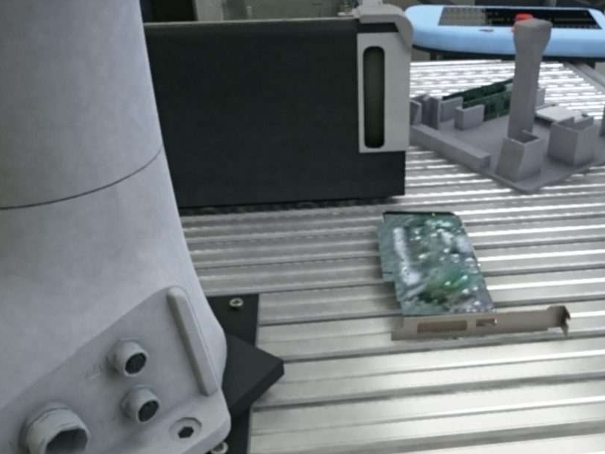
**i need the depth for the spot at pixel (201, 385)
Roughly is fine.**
35 centimeters

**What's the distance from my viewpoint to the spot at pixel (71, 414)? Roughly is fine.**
29 centimeters

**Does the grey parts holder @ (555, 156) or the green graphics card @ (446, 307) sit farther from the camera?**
The grey parts holder

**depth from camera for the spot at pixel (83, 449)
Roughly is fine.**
29 centimeters

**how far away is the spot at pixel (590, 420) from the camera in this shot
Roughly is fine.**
35 centimeters

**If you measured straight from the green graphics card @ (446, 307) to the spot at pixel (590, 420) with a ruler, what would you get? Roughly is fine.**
11 centimeters

